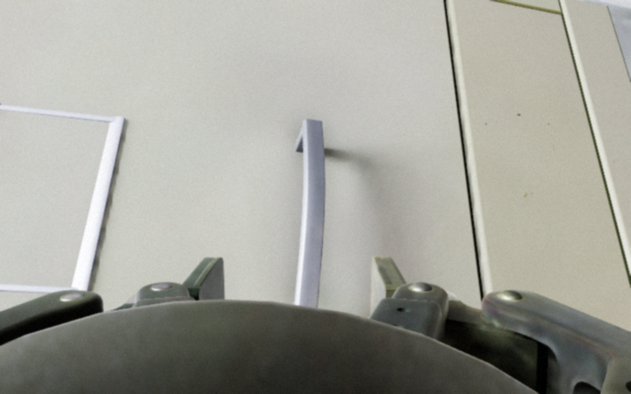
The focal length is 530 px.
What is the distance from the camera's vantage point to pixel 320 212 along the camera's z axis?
226 millimetres

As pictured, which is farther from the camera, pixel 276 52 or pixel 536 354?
pixel 276 52

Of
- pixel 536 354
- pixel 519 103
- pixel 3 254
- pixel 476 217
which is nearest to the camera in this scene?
pixel 536 354

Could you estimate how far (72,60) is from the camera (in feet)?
0.86

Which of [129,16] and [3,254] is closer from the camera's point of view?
[3,254]

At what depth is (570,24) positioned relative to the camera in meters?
0.36

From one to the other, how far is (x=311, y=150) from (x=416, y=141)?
0.245ft

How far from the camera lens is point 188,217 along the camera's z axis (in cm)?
24.1

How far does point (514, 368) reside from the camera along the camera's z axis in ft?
0.36

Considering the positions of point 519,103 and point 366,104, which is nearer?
point 366,104

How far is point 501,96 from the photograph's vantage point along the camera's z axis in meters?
0.32

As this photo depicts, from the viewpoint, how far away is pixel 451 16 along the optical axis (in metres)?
0.34

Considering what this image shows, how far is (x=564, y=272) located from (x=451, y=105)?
0.11 m

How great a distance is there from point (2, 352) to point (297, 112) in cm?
25.4

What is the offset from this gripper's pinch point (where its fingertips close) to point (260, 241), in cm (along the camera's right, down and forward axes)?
(-2.0, -0.9, 7.4)

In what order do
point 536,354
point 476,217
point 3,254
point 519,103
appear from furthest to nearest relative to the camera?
1. point 519,103
2. point 476,217
3. point 3,254
4. point 536,354

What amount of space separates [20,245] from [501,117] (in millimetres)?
257

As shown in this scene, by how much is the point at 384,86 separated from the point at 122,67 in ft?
0.46

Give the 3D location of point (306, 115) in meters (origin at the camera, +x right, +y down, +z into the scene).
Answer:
(-0.005, -0.043, 0.280)

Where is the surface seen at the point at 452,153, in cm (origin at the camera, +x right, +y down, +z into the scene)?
(7.5, -2.4, 29.1)

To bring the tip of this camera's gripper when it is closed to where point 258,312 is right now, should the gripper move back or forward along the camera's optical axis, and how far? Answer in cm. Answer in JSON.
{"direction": "back", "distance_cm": 13.7}

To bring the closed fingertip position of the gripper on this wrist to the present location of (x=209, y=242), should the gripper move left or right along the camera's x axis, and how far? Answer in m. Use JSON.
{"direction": "left", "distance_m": 0.041}

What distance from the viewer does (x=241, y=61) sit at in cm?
28.6

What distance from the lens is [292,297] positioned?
0.774 feet

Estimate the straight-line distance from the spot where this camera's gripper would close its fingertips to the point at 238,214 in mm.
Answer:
86

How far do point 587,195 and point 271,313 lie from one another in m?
0.31

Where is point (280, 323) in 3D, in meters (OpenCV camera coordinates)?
(-0.002, 0.007, 0.031)
